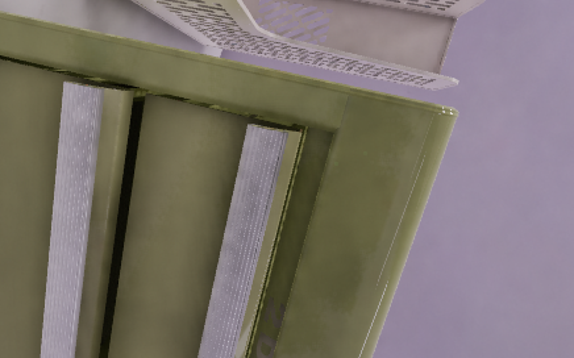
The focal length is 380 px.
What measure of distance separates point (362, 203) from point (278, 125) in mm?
40

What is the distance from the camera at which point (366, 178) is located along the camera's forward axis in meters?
0.131

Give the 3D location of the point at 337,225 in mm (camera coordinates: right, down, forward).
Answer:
(16, 16, 136)

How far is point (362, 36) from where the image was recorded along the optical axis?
446mm

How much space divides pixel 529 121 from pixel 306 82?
540 mm

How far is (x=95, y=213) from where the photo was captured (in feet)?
0.443

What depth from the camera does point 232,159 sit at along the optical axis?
5.45 inches

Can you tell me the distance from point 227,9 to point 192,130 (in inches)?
5.32

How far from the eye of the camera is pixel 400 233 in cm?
13.7

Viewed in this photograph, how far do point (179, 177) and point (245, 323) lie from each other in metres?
0.061

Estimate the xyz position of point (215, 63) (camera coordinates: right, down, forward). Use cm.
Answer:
(-2.5, -3.9, 12.4)

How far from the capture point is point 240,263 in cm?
12.9

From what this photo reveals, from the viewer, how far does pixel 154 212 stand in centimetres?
14.6

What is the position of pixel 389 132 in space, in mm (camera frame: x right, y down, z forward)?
(32, -16, 127)

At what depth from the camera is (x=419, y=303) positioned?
48.6cm

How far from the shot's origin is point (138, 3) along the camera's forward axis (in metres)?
0.264

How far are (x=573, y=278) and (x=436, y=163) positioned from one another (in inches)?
19.15
